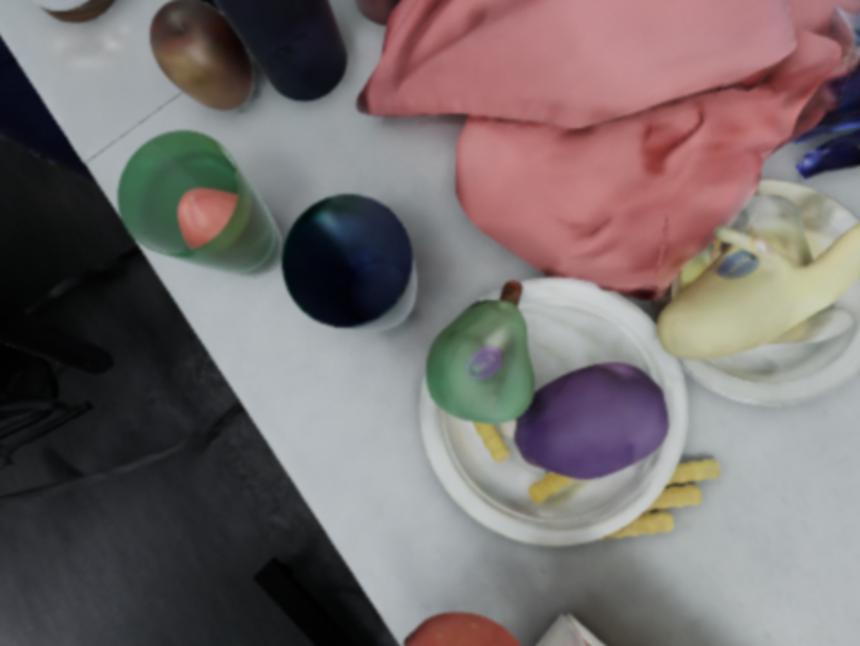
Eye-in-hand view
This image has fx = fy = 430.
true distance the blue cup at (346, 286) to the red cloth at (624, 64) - 22.0 cm
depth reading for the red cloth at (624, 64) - 23.1 cm
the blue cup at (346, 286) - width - 8.0 cm
